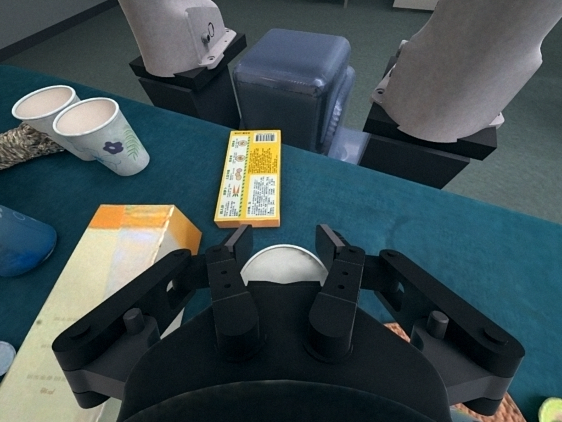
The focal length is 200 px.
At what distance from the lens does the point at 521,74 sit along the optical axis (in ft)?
0.754

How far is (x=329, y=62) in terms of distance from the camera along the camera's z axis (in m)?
0.384

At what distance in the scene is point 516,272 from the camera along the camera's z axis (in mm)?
213

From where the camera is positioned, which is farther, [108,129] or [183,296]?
[108,129]

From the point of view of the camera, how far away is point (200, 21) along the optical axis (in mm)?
388

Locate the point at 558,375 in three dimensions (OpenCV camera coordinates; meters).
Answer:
(0.234, 0.138, 0.171)

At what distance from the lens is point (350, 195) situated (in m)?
0.269

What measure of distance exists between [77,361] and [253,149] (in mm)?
265

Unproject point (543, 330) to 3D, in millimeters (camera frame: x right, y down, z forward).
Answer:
(241, 110, 187)

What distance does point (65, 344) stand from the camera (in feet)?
0.191

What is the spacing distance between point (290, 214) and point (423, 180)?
0.830 ft

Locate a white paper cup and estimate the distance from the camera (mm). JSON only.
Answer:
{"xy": [105, 126], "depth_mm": 236}

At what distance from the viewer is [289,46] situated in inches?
16.52

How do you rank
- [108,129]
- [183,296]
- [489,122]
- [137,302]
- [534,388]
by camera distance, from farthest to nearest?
1. [489,122]
2. [108,129]
3. [534,388]
4. [183,296]
5. [137,302]

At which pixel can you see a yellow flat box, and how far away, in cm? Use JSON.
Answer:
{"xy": [260, 173], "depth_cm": 26.7}

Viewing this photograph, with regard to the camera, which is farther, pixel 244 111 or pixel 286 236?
pixel 244 111

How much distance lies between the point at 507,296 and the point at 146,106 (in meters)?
0.589

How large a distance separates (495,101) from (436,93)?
0.073m

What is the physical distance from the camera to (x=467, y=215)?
0.247 m
